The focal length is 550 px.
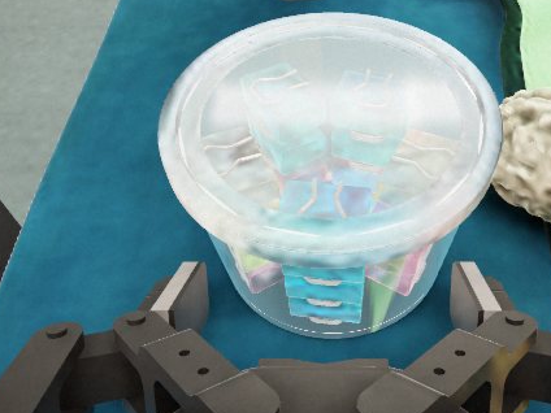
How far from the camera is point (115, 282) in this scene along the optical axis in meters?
0.22

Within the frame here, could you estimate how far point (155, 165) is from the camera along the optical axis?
0.26m

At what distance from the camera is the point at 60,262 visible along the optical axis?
0.23 metres

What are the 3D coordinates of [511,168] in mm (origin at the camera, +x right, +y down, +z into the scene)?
(87, -14, 194)

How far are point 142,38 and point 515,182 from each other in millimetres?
222

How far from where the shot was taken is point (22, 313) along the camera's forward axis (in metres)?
0.22

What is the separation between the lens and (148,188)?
24.9cm

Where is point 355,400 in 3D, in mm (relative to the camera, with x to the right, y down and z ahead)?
(17, 41, 116)

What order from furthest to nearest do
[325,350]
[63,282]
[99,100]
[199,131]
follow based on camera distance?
[99,100] → [63,282] → [325,350] → [199,131]

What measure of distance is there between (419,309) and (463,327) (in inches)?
1.29

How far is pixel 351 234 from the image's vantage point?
0.14 metres

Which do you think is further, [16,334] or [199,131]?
[16,334]

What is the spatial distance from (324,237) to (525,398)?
6.8 centimetres

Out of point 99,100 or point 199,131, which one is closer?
point 199,131

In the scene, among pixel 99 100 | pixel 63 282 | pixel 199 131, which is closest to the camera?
pixel 199 131

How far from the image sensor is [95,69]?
0.30 m

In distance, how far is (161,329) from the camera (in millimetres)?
148

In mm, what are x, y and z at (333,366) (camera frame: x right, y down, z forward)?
(14, 37, 129)

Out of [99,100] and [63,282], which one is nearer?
[63,282]

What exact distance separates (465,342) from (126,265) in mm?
144

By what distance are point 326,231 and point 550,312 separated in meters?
0.11

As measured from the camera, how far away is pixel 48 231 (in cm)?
24.0

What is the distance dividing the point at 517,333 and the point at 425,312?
65mm
